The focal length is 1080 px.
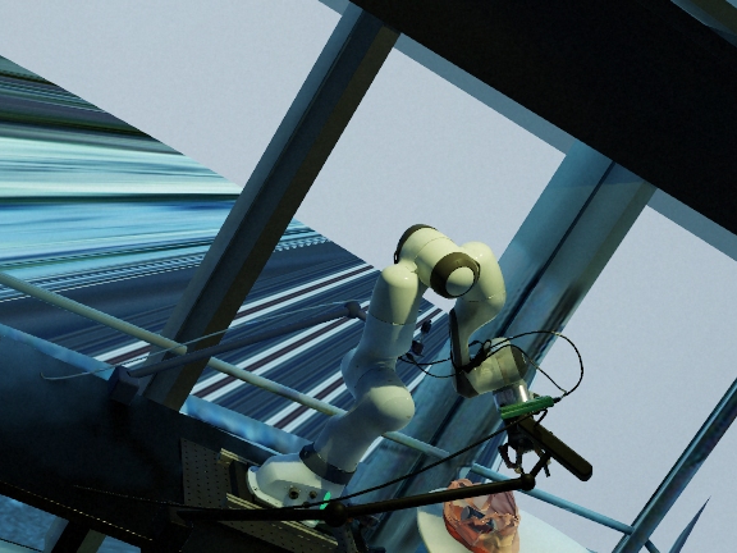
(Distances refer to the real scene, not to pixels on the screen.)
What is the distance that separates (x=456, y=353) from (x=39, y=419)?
93.9 centimetres

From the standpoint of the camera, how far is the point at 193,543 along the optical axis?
219.9 cm

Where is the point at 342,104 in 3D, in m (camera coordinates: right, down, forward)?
(-0.074, -0.484, 3.045)

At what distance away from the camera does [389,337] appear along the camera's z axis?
2337 mm

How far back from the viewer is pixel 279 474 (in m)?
2.439

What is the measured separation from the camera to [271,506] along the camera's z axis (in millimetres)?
2420

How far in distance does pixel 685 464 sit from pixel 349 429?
78.02 inches

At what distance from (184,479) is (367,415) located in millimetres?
427

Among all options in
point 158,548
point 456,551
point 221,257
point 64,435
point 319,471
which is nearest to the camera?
point 158,548

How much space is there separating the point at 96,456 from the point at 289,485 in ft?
1.419

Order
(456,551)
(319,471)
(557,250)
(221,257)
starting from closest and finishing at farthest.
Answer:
(319,471)
(456,551)
(221,257)
(557,250)

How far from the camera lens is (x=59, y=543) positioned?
94.38 inches

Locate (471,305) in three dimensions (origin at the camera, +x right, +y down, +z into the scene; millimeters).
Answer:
(231, 65, 2429)

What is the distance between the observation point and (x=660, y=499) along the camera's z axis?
398.7 centimetres

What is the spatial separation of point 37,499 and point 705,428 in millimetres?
2750

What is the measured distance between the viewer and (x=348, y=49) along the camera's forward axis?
3143 millimetres

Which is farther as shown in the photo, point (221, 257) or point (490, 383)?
point (221, 257)

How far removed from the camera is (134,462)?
2357mm

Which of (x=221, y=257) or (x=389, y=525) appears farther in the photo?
(x=389, y=525)

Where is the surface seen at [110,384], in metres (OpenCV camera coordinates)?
(-0.615, 0.258, 2.590)

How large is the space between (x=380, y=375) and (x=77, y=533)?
754 mm

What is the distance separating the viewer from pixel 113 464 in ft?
7.551

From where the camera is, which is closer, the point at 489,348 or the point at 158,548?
the point at 158,548
